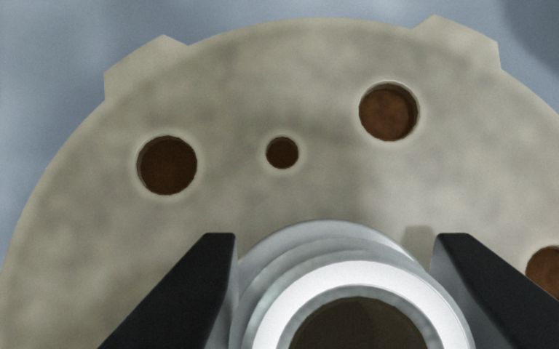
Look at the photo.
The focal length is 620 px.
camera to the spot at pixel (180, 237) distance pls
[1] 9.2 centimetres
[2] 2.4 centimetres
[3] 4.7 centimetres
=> 1
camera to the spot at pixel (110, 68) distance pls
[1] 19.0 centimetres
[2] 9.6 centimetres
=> 2
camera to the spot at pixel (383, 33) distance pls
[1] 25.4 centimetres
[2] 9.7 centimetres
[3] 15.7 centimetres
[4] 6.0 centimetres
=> 2
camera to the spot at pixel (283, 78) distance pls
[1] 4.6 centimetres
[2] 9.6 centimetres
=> 2
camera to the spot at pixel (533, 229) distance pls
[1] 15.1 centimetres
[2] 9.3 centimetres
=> 2
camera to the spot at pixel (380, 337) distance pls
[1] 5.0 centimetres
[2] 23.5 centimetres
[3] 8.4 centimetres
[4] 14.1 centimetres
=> 3
